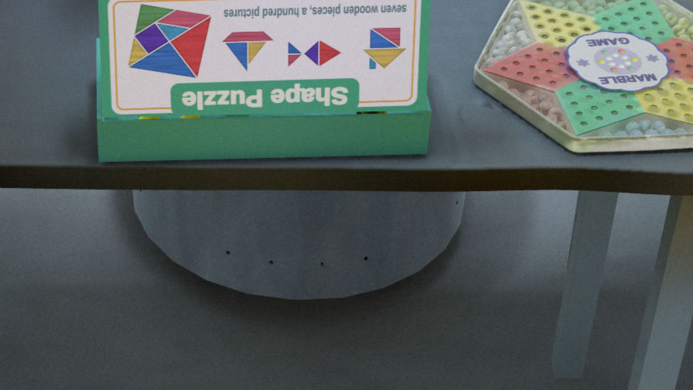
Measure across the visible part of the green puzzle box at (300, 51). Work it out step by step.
Physical size ≈ 30.0 cm
Edge pixels: (96, 58), (428, 48)
Size in the image = √((428 - 96)² + (58 - 48)²) = 332 px
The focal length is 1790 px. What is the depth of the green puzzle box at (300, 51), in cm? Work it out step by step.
Depth = focal length × physical size / size in the image = 1790 × 30.0 / 332 = 161.7 cm
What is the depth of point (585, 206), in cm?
231.4
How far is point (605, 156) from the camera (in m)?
1.704
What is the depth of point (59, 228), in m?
2.717
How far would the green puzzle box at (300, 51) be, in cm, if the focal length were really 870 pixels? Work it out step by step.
Depth = focal length × physical size / size in the image = 870 × 30.0 / 332 = 78.6 cm
